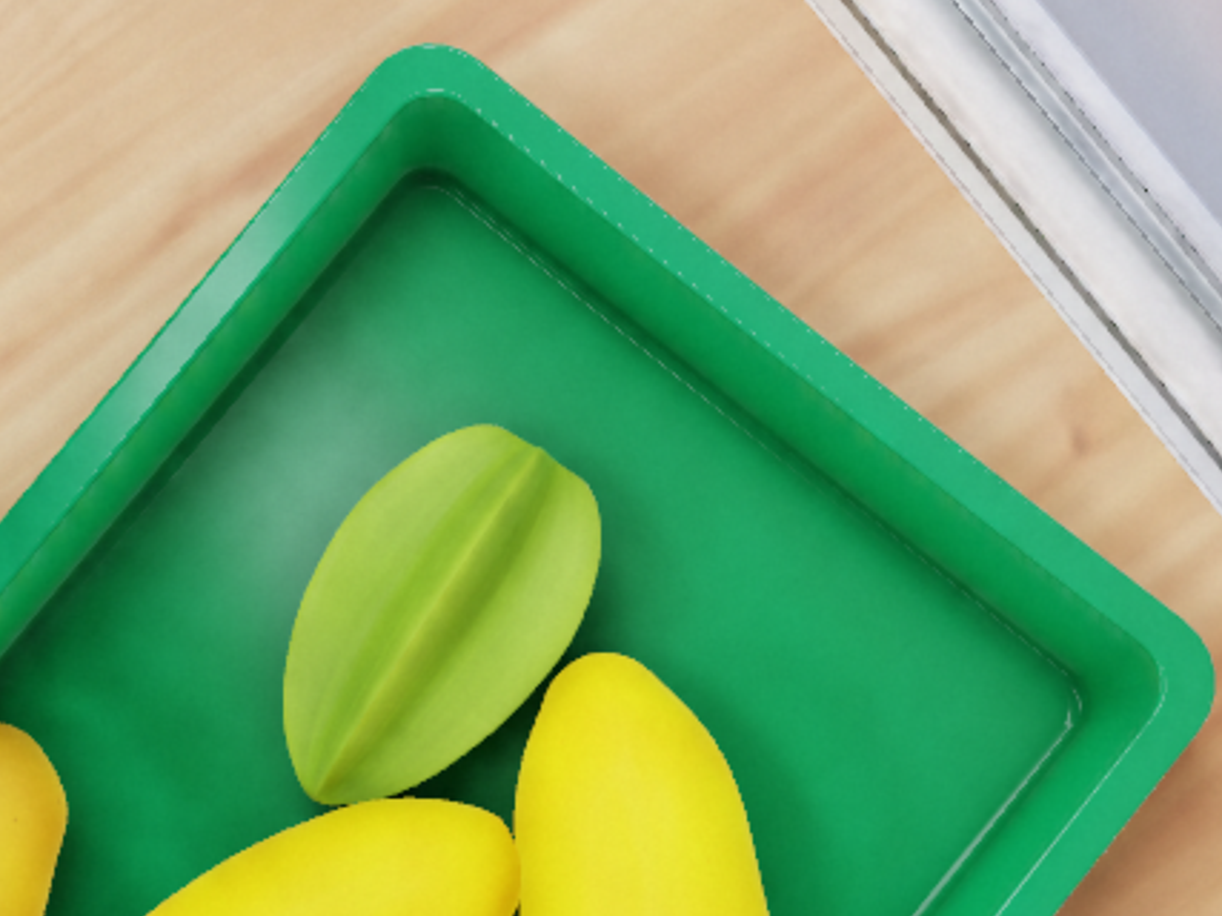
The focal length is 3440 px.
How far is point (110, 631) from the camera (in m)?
0.854
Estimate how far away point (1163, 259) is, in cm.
92.1
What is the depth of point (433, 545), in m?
0.819
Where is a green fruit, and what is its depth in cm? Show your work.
Position in the image: (419, 662)
Endpoints: (303, 787), (550, 458)
Span in the image = √((550 − 303)² + (787 − 458)²) = 411 px
Physical span ≈ 9.8 cm
Depth = focal length × physical span ÷ span in the image = 3440 × 9.8 ÷ 411 = 82.0 cm
